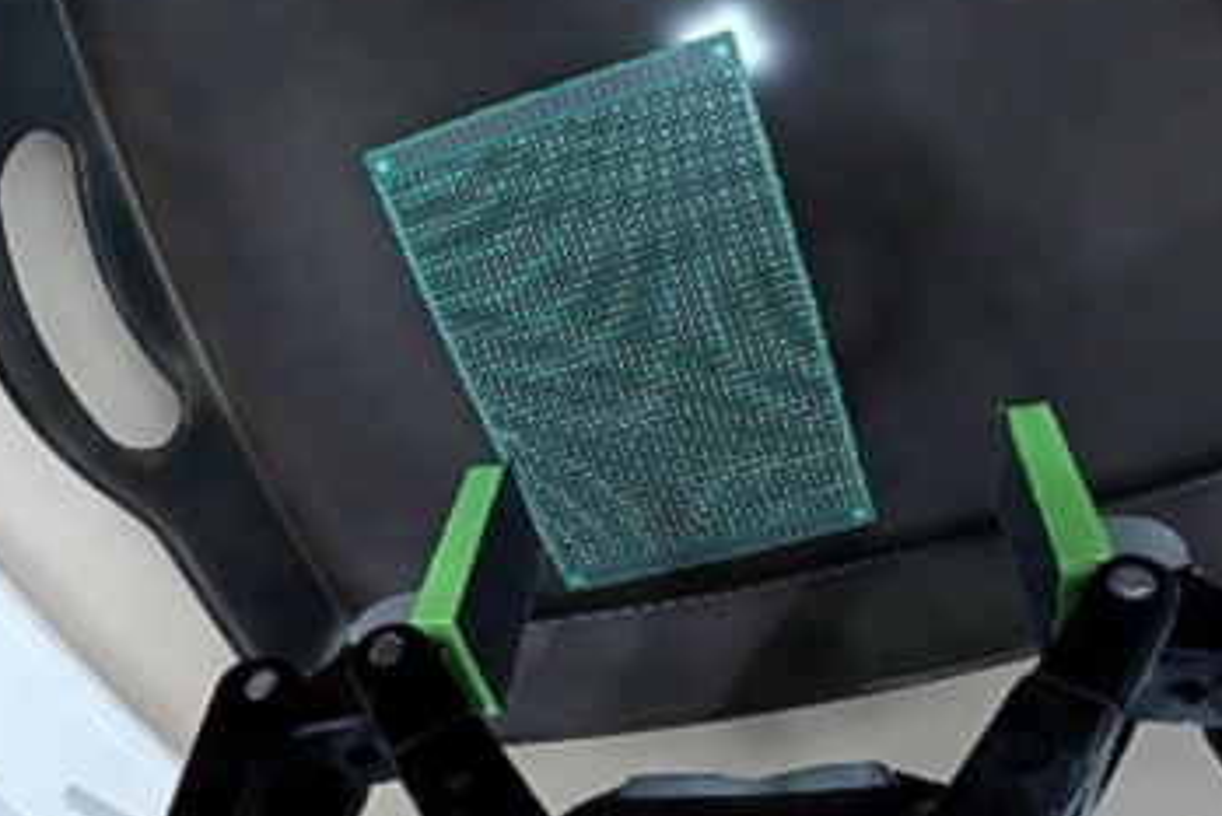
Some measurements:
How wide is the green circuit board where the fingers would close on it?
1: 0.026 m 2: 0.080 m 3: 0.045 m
2
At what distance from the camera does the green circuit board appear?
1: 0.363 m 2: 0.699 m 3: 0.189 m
3
